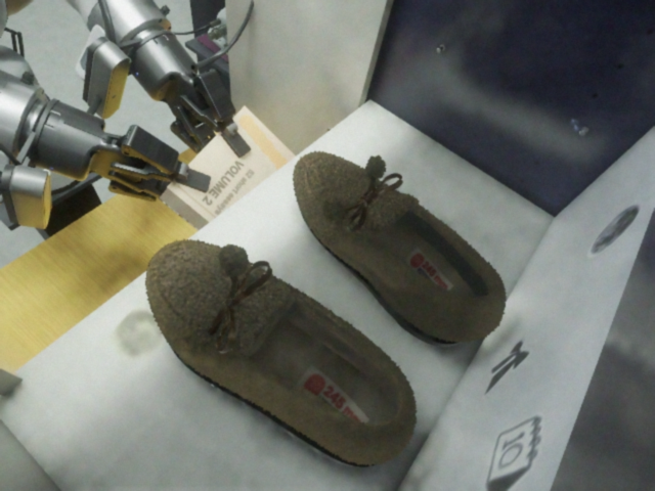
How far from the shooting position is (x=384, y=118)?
0.544 metres

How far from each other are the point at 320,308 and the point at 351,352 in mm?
42

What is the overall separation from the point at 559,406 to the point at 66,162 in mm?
476

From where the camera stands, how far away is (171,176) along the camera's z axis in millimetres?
464

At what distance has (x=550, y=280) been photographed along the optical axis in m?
0.333

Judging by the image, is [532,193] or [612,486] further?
[532,193]

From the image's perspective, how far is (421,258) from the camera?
0.382 meters

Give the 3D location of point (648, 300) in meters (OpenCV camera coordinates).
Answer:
(0.136, 0.023, 0.170)

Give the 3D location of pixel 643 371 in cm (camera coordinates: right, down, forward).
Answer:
(11.2, 4.5, 14.1)

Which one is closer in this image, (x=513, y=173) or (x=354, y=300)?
(x=354, y=300)

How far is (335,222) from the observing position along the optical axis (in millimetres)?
363

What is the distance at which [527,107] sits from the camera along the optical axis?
0.434m

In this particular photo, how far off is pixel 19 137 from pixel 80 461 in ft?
1.032

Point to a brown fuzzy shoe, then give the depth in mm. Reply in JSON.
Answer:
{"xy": [302, 369], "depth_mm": 318}

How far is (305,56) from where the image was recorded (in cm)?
55.5

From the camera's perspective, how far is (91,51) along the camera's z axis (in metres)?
0.431

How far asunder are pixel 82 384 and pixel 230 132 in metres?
0.331

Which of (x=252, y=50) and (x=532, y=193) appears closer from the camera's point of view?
(x=532, y=193)
